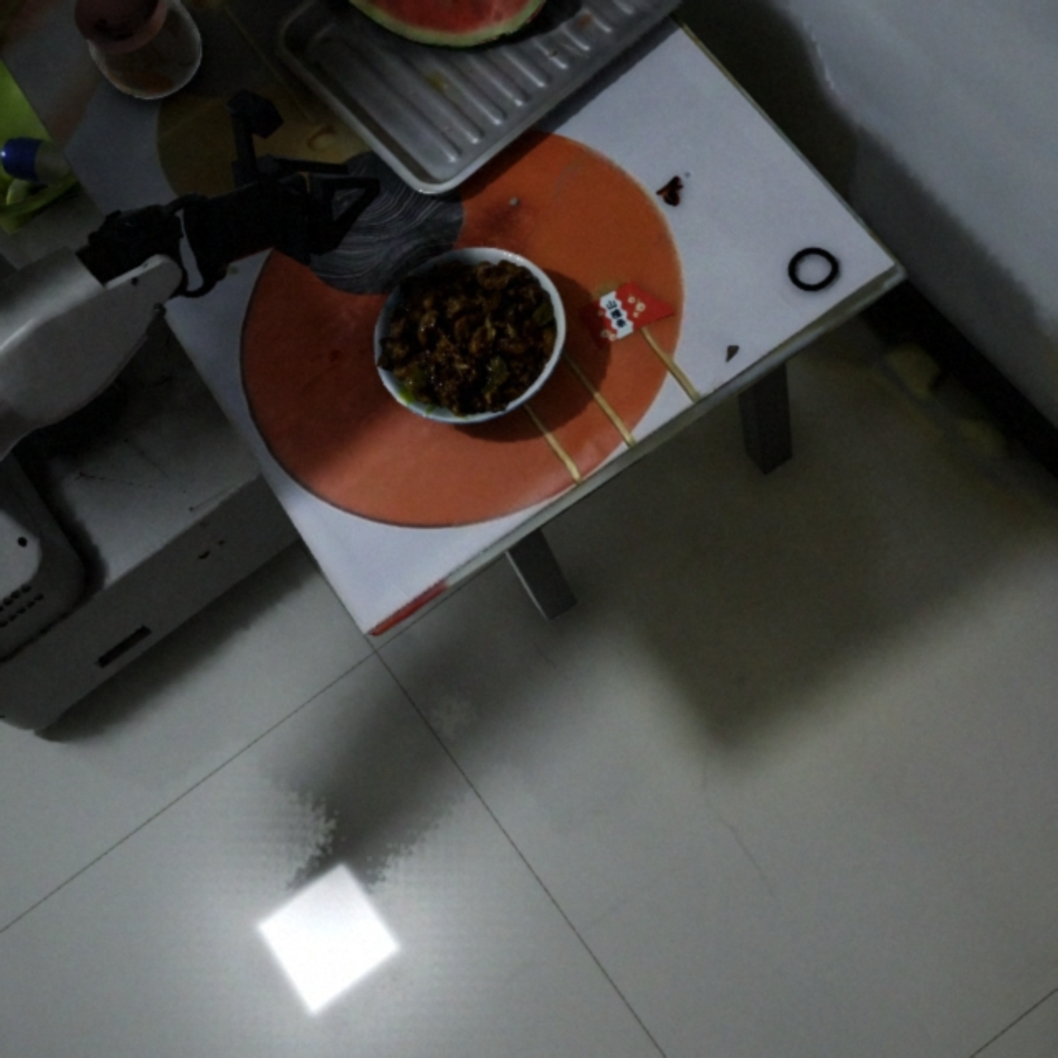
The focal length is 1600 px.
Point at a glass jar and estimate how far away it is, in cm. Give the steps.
Position in the image: (169, 57)
Endpoints: (111, 80), (198, 29)
Size in the image = √((198 − 111)² + (80 − 29)²) = 101 px
Physical size ≈ 10.6 cm
Distance = focal length × physical size / size in the image = 1600 × 10.6 / 101 = 167.9 cm
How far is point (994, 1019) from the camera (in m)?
1.741
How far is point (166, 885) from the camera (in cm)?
196.3
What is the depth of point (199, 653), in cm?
206.3
